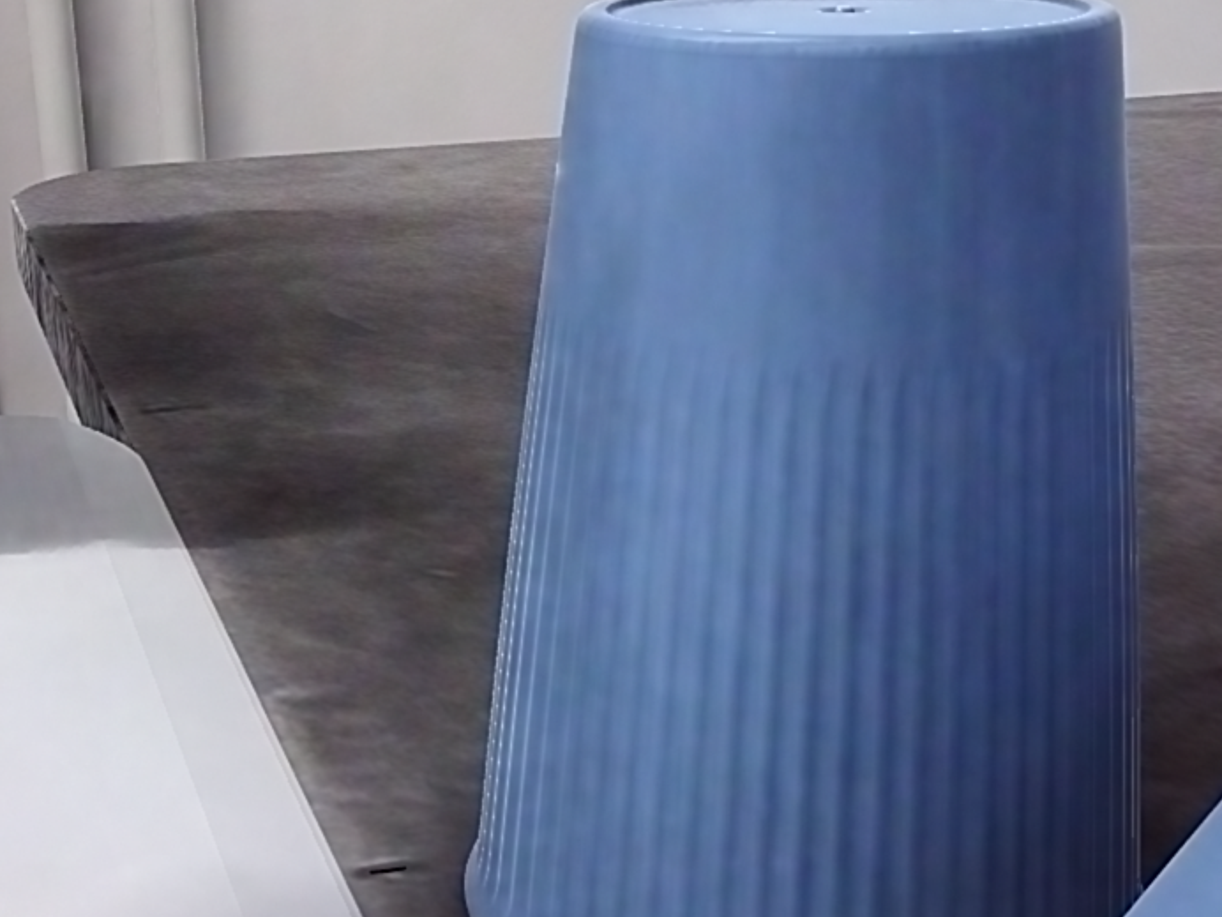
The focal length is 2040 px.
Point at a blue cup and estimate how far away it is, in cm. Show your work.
Pixel: (799, 652)
Edges: (510, 531), (1137, 531)
Span in pixels = 1137 - 510 = 627 px
Physical span ~ 6.7 cm
Distance = focal length * physical span / span in pixels = 2040 * 6.7 / 627 = 21.8 cm
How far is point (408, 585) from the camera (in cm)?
35.8
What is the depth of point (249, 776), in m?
0.286
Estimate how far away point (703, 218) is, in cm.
19.9
